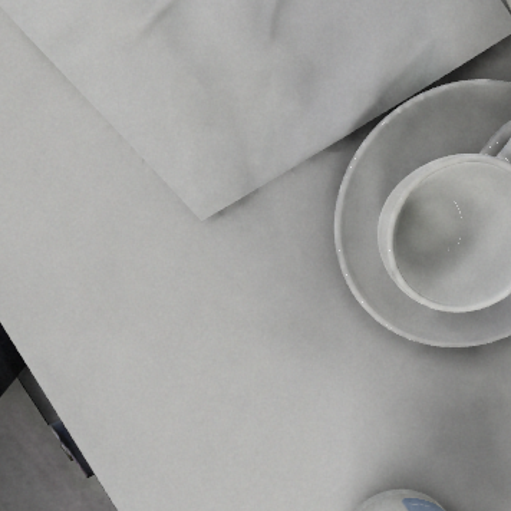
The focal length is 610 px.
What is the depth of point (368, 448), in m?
0.328
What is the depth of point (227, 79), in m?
0.282
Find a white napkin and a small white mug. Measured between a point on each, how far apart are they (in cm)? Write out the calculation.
White napkin: pixel (160, 13), depth ≈ 27.3 cm
Small white mug: pixel (491, 221), depth ≈ 27.3 cm
Difference across the image ≈ 17.5 cm
Depth difference = 27.3 − 27.3 = 0.0 cm
Straight-line distance = √(difference across the image² + depth difference²) = √(17.5² + 0.0²) = 17.5 cm
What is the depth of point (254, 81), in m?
0.281
